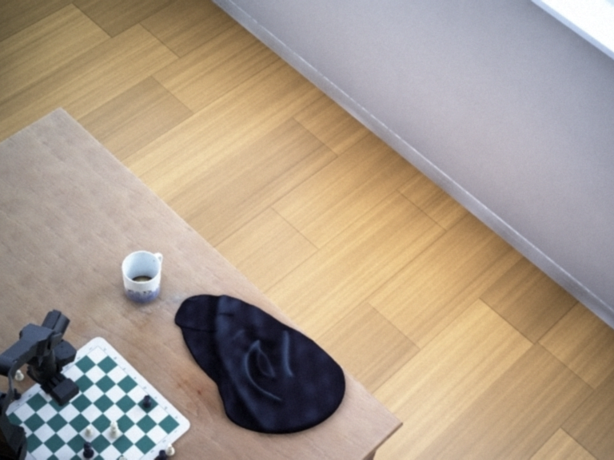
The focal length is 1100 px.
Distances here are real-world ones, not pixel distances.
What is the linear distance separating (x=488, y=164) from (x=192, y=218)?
42.96 inches

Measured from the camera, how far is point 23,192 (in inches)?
122.85

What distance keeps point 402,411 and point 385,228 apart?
745 mm

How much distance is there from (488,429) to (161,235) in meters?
1.333

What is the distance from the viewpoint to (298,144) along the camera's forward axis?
14.077ft

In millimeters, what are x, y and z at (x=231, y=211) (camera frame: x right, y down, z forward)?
(-278, -69, 4076)

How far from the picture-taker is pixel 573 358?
12.640 ft

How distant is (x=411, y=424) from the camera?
3.648m

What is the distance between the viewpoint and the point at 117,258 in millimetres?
3024

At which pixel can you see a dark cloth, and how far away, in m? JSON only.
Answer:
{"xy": [259, 362], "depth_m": 2.848}

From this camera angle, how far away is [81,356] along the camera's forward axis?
284.1 cm

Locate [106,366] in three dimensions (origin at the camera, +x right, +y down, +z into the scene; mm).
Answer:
(-511, 348, 2832)

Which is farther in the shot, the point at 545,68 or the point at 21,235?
the point at 545,68

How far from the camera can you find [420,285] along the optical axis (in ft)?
13.018

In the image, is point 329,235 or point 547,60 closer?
point 547,60

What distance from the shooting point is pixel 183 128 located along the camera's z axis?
4278 mm

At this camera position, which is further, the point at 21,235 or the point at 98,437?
the point at 21,235

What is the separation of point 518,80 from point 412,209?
760 millimetres
